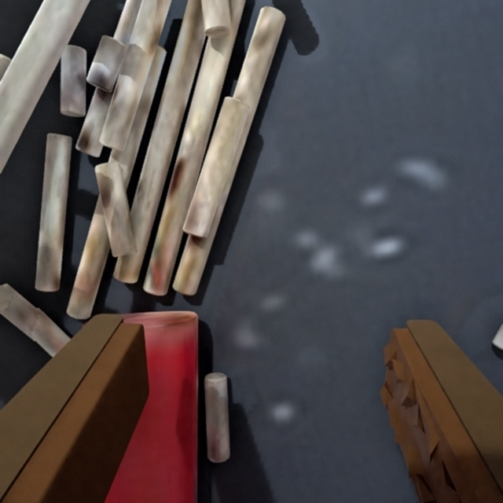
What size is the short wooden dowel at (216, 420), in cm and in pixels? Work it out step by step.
Actual span ≈ 1.9 cm
Opposite edges: (215, 372), (218, 462)
Span in the image = √((218 - 215)² + (462 - 372)²) = 90 px
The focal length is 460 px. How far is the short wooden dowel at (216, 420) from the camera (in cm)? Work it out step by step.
Distance = focal length · actual span / span in the image = 460 · 1.9 / 90 = 9.7 cm
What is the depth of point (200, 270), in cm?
9.5
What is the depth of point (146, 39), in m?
0.088
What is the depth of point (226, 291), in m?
0.099
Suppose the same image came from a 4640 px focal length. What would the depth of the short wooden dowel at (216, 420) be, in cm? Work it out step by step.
Distance = focal length · actual span / span in the image = 4640 · 1.9 / 90 = 98.0 cm
